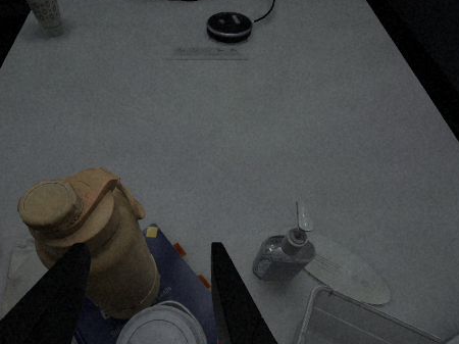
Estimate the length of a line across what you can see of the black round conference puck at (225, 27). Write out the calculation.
Physical size ≈ 13.1 cm
Opposite edges: (207, 27), (251, 27)
Size in pixels = 251 - 207 = 44 px
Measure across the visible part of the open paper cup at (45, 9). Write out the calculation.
Physical size ≈ 7.3 cm
Opposite edges: (35, 16), (57, 3)
Size in pixels = sqrt((57 - 35)^2 + (16 - 3)^2) = 26 px
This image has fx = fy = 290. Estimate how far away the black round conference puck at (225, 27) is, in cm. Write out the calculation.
Depth = focal length * physical size / size in pixels = 290 * 13.1 / 44 = 86.3 cm
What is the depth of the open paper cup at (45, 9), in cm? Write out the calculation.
Depth = focal length * physical size / size in pixels = 290 * 7.3 / 26 = 81.4 cm
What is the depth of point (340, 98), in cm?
73.0
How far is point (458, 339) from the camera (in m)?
0.32
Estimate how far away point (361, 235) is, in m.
0.52
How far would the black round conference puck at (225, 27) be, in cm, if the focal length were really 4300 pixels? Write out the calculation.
Depth = focal length * physical size / size in pixels = 4300 * 13.1 / 44 = 1280.2 cm
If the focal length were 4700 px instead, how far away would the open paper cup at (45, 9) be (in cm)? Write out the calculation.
Depth = focal length * physical size / size in pixels = 4700 * 7.3 / 26 = 1319.6 cm
